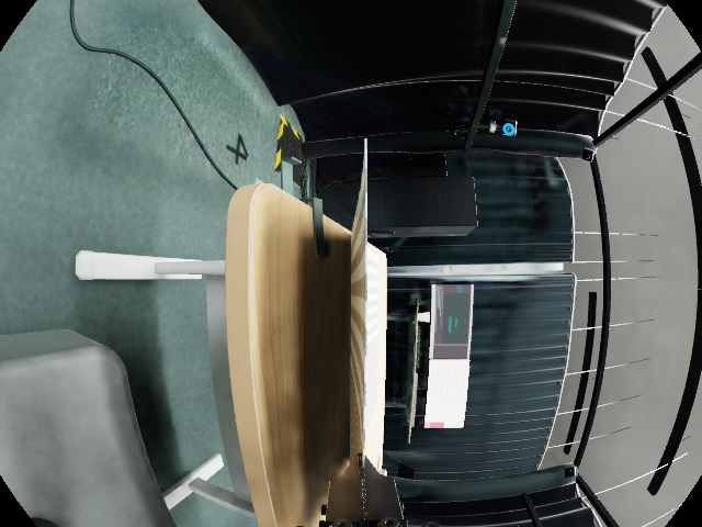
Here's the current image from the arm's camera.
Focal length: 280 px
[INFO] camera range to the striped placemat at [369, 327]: 0.44 metres
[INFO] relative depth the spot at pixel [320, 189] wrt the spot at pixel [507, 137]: 0.55 metres
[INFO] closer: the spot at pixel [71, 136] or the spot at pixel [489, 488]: the spot at pixel [71, 136]
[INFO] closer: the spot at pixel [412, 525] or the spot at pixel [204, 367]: the spot at pixel [204, 367]
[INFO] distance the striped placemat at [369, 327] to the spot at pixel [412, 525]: 1.79 metres
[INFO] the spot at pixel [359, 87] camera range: 1.26 metres
